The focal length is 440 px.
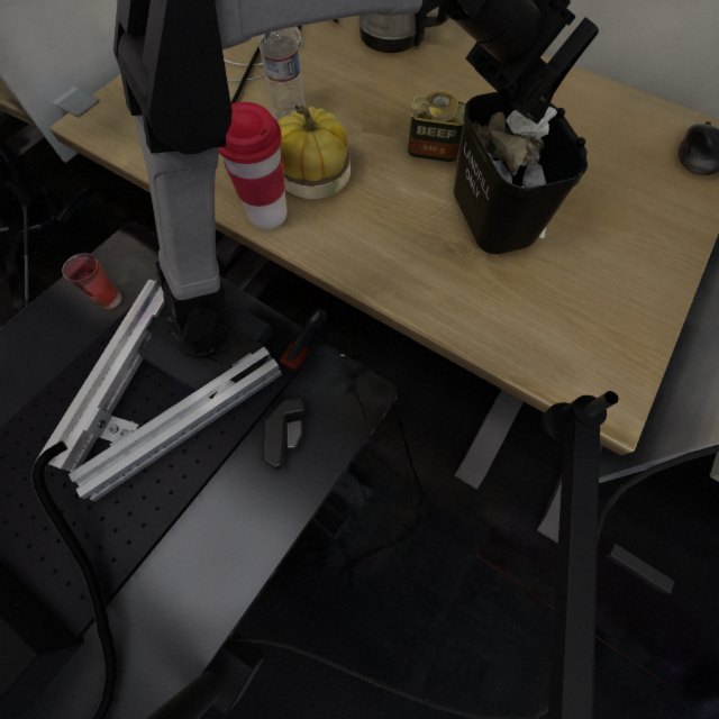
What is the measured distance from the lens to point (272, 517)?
0.592m

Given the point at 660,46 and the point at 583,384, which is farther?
the point at 660,46

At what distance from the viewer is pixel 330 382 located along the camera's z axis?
0.676 m

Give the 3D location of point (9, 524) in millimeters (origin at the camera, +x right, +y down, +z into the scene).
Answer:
(-461, 217, 575)

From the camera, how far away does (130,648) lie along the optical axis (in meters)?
0.527

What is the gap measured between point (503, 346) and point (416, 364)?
81.2cm

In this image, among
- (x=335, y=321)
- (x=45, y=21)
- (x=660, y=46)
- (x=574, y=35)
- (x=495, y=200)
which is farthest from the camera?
(x=335, y=321)

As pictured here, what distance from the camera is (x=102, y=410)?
0.606m

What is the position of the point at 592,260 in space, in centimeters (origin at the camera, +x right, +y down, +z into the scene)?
(38.8, -16.5, 72.6)

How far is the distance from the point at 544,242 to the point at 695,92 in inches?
22.76

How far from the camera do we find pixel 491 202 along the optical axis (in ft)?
2.064

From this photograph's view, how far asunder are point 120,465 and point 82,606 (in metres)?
0.170

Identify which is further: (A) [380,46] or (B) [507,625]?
(B) [507,625]

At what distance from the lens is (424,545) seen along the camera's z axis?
4.091ft

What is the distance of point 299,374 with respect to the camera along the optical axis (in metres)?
0.682

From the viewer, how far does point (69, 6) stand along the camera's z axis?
81.5cm

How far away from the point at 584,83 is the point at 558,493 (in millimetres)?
1032
